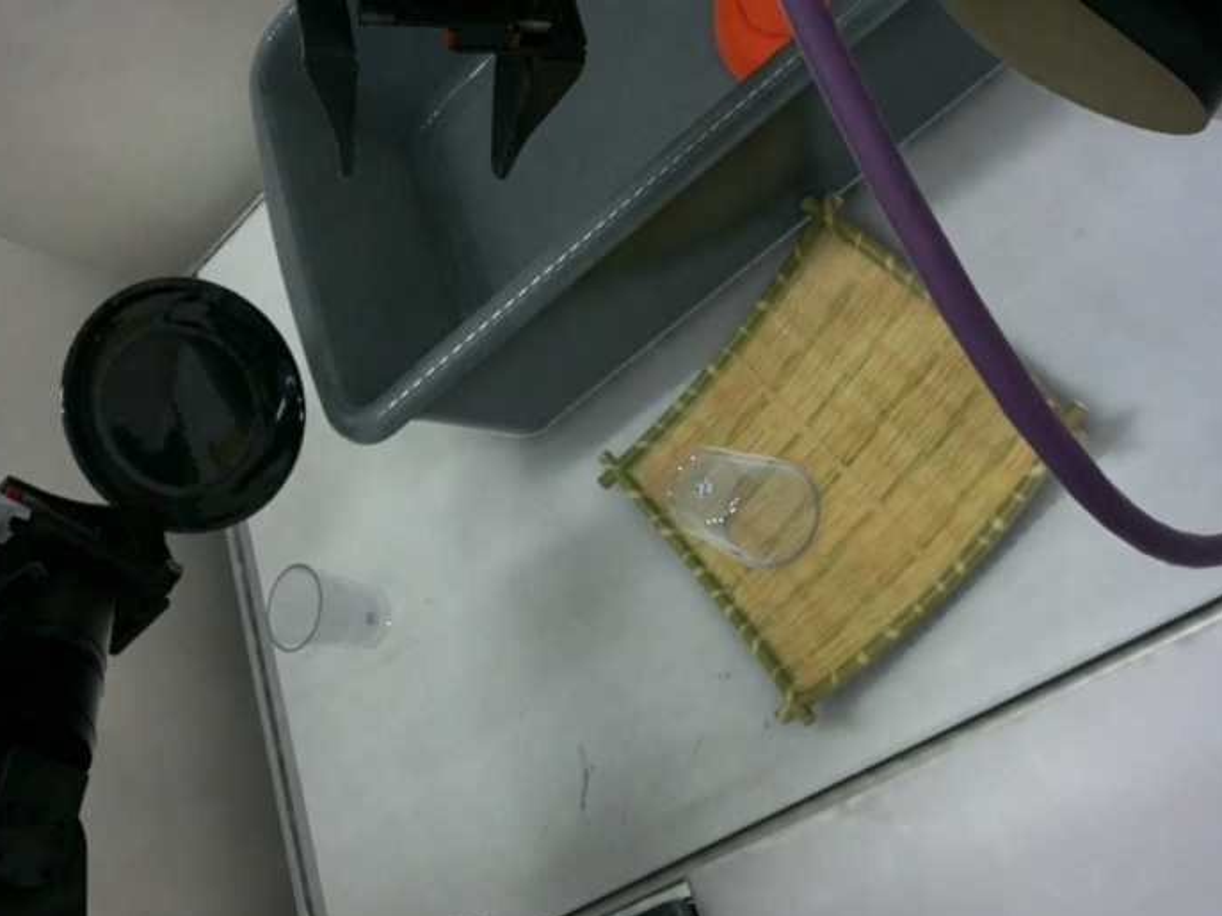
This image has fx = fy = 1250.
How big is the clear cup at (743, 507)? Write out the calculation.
True span ≈ 9.1 cm
Opposite edges: (667, 488), (817, 526)
Span in pixels = sqrt((817 - 667)^2 + (526 - 488)^2) = 155 px
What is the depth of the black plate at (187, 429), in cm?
74.8
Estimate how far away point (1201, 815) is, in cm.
55.5
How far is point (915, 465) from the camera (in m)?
0.678
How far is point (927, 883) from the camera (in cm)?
63.0
